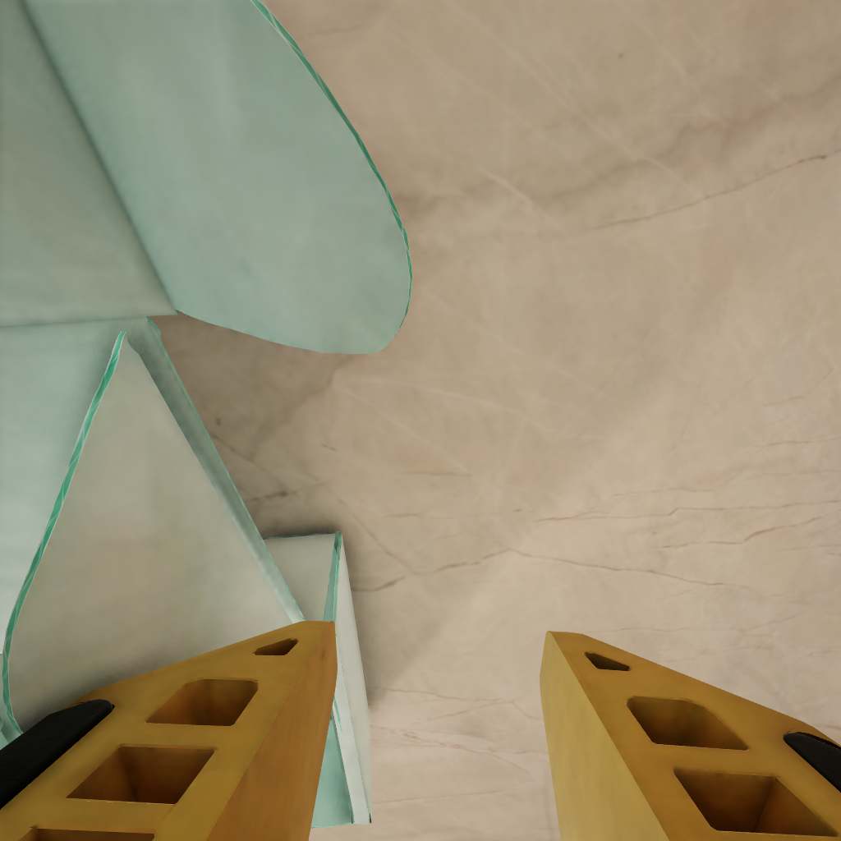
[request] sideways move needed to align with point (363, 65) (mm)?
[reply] Left 19 mm
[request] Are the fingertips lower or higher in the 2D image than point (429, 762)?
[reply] Higher
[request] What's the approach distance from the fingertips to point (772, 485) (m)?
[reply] About 0.09 m
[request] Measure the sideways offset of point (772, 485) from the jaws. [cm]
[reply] Right 12 cm
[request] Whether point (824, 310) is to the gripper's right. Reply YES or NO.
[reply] YES
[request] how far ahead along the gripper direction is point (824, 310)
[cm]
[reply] About 9 cm
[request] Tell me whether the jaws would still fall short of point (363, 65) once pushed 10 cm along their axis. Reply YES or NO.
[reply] NO
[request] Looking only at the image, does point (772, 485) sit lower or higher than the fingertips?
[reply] Higher
